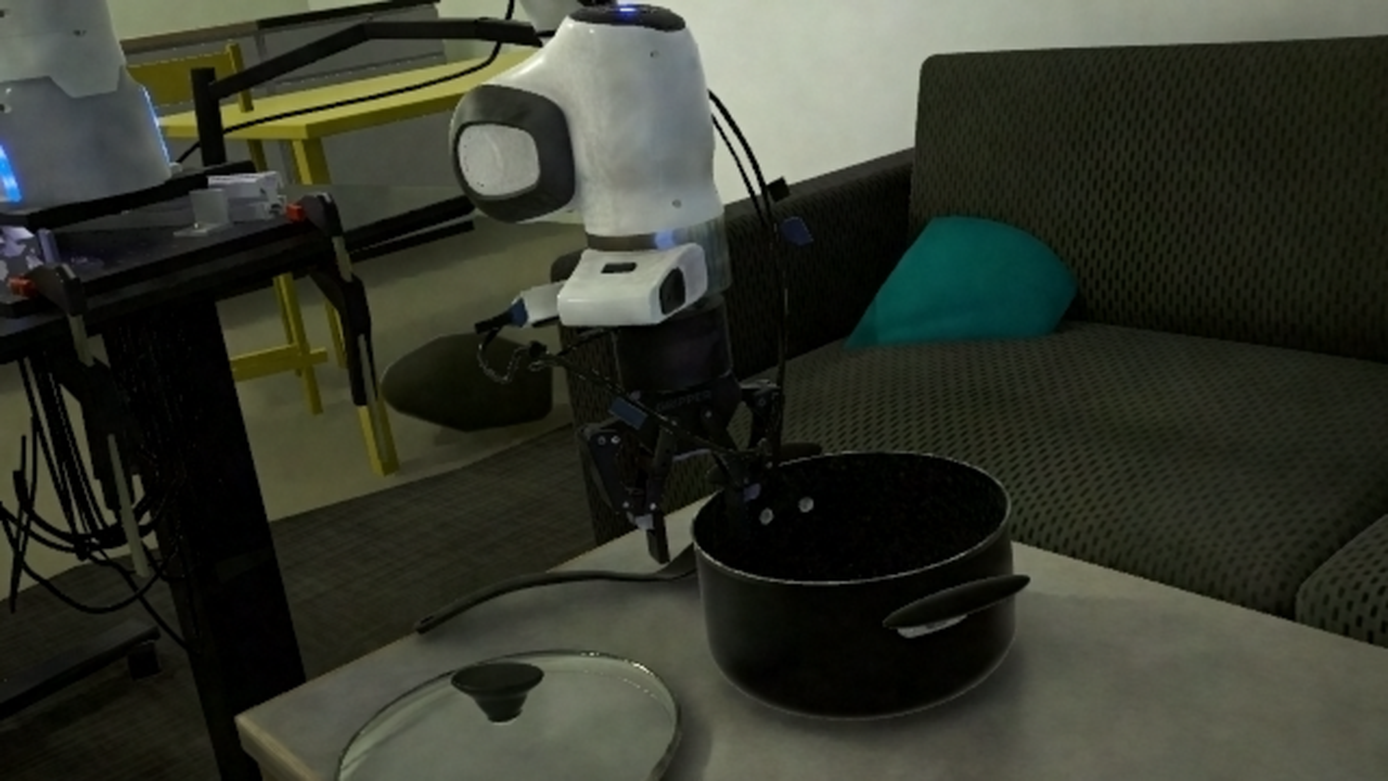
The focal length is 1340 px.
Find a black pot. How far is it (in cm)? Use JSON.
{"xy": [883, 582], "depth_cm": 84.6}
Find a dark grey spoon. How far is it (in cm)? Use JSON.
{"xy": [682, 560], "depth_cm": 115.8}
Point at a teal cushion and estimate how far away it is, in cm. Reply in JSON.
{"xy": [990, 263], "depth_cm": 168.0}
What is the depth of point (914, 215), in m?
1.859
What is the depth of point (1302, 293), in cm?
145.4
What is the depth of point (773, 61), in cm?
231.3
